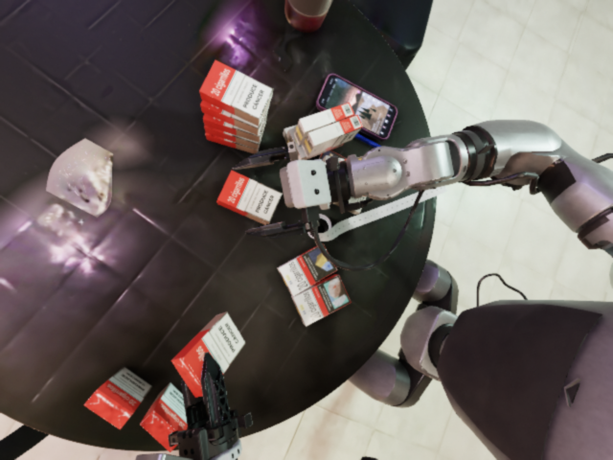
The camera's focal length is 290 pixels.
(1) how far the flat cigarette pack at (296, 277) from the translucent wrapper scrap at (78, 180)
Tell me briefly.
Solution: My estimate is 38.3 centimeters.
(2) checking depth order, point (98, 404) or the flat cigarette pack at (296, 277) nearer the camera? Tell me briefly.
Solution: The nearer one is point (98, 404).
(3) What is the distance between the camera and point (465, 106)? Tell me briefly.
Solution: It's about 154.5 centimeters away.
(4) Next: depth of point (130, 37) minus depth of point (507, 314). Tell me briefly.
Solution: Just about 12.9 centimeters.
(5) So how far away from us is the translucent wrapper scrap at (78, 180) in this picture? Tell me briefly.
Solution: 46.5 centimeters.
